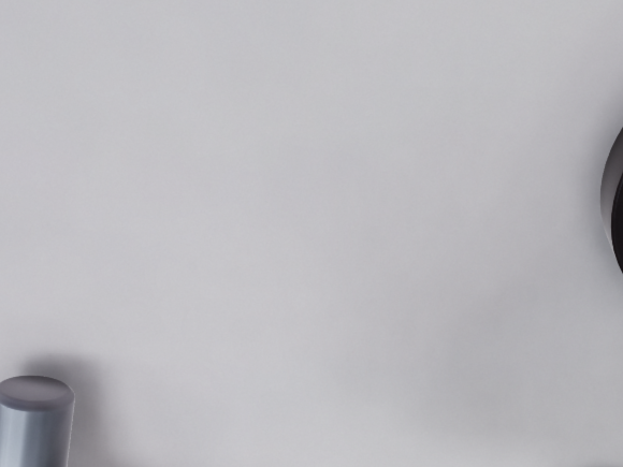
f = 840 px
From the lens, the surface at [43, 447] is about 13.3 centimetres away.
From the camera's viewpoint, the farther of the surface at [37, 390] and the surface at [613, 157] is the surface at [37, 390].
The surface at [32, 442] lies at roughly 13.2 centimetres from the camera.
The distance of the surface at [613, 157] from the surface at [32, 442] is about 9.7 centimetres.
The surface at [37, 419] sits 13.1 centimetres from the camera.
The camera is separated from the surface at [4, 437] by 13.2 centimetres.
